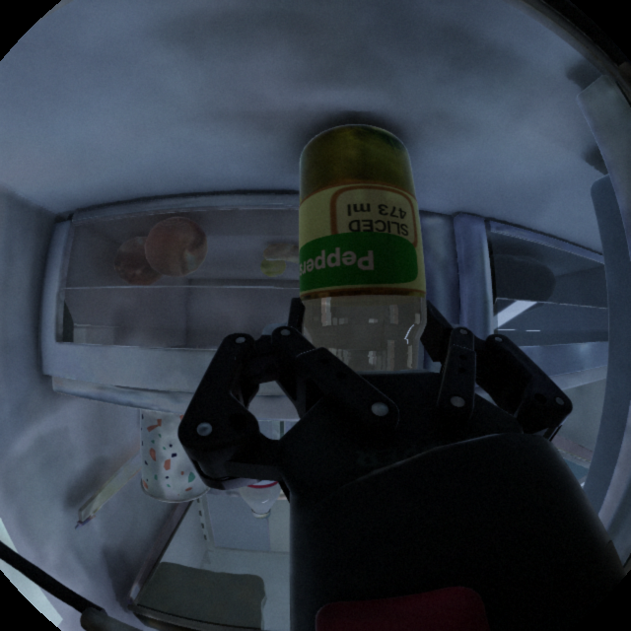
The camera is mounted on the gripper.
Operator: I need to know which is nearer the camera, the surface at column 176, row 177 or the surface at column 179, row 122.
Robot: The surface at column 179, row 122
Operator: What's the z-distance of the surface at column 507, row 148 from the camera? A rough figure will do. Spell it out.
Robot: Thirteen centimetres
Operator: Is the distance from the camera to the surface at column 561, row 430 greater than the distance to the surface at column 14, row 268?
Robot: Yes
Operator: Compute the norm of the vector from the surface at column 176, row 177 to the surface at column 179, row 122. A rough figure will do. Spell it out.
Robot: Seven centimetres
Operator: How far away does the surface at column 209, row 136 sit from the point where this was shot? A rough figure will do. Spell it out.
Robot: Fourteen centimetres
Operator: Estimate how far from the lens the surface at column 324, row 217 is. A rough figure will do. Spell it out.
Robot: Thirteen centimetres
